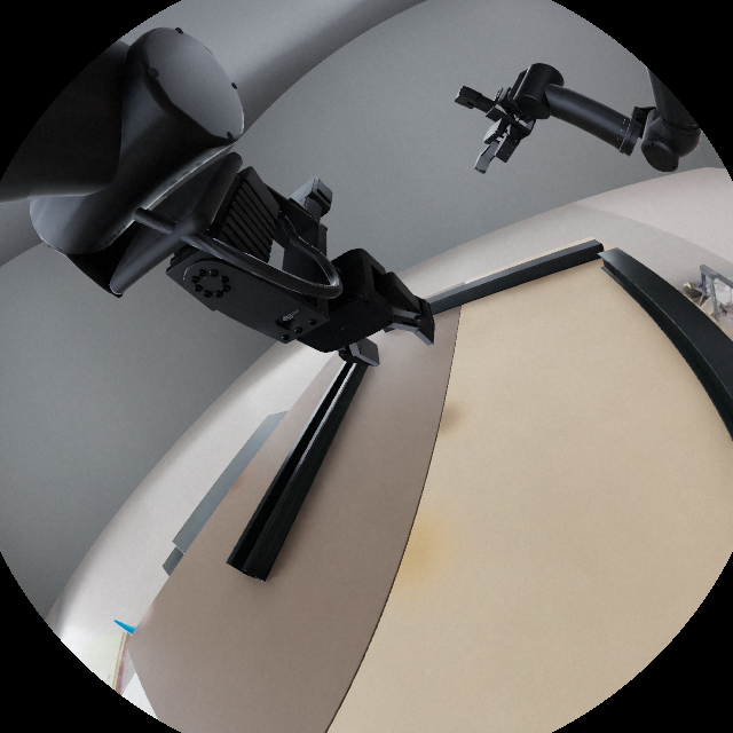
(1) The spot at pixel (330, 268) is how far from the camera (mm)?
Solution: 178
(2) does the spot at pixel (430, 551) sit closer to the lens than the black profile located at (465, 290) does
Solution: Yes.
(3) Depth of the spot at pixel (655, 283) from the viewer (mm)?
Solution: 171
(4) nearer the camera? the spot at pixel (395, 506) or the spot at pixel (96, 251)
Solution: spot at pixel (96, 251)
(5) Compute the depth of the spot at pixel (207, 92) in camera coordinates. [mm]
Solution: 66
